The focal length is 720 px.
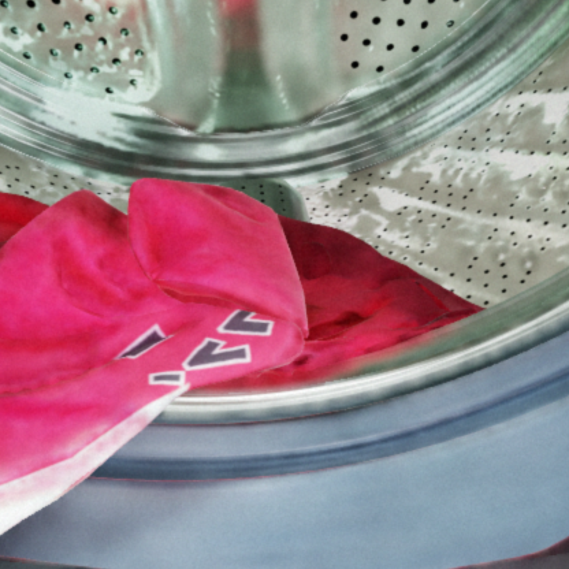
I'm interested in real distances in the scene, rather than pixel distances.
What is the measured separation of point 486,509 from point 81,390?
10.8 cm

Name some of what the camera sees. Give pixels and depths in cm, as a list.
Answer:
- red clothes [71, 343]: 17.4 cm

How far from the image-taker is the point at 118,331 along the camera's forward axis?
17.3cm

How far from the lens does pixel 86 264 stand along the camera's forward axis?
0.176 m

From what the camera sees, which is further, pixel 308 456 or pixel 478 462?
pixel 308 456

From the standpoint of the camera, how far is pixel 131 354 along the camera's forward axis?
16.6 cm

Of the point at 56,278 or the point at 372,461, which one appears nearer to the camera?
the point at 56,278

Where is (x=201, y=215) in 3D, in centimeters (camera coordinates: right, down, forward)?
(-2.2, -1.9, 19.5)

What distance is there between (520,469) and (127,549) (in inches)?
4.19

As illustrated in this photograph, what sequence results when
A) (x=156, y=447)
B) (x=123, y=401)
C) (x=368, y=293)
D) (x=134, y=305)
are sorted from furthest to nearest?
(x=368, y=293)
(x=156, y=447)
(x=134, y=305)
(x=123, y=401)

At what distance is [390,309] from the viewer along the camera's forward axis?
0.296 m

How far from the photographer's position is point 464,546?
7.20 inches

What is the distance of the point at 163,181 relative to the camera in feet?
0.660

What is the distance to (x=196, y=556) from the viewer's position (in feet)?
0.627

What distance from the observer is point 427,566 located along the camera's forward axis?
18.2 cm

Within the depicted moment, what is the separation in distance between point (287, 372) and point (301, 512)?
5.7cm

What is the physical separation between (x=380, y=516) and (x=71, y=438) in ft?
0.292

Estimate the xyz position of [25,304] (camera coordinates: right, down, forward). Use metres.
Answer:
(-0.062, 0.005, 0.174)
